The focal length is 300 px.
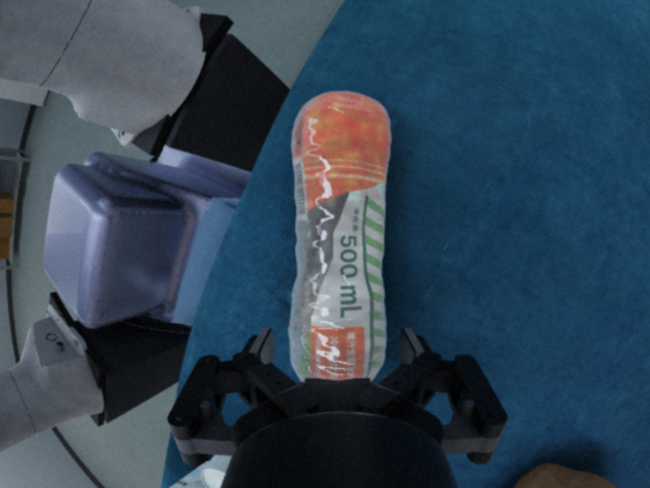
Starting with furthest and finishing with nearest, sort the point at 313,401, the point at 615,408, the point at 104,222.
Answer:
the point at 104,222
the point at 615,408
the point at 313,401

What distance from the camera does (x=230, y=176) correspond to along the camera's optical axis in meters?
0.66

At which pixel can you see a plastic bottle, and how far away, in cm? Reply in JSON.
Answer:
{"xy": [349, 328], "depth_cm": 16.4}

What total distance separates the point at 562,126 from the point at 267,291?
0.28 m

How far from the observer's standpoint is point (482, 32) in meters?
0.18

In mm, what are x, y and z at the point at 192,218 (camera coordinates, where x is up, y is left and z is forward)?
(42, 215, 449)

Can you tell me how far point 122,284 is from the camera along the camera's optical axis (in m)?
0.36

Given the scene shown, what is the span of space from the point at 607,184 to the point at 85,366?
26.68 inches

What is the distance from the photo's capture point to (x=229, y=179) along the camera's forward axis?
657 mm

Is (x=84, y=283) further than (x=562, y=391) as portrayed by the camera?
Yes

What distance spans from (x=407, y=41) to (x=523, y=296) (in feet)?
0.73

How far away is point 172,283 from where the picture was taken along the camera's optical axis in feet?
1.53

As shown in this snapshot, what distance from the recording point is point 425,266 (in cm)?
20.8

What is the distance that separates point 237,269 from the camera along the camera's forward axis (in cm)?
25.6

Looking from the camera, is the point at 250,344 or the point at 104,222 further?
the point at 104,222

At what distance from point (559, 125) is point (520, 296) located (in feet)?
0.46

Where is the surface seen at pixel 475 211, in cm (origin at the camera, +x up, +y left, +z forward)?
(2.4, -10.8, 19.5)

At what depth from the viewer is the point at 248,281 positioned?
253 mm
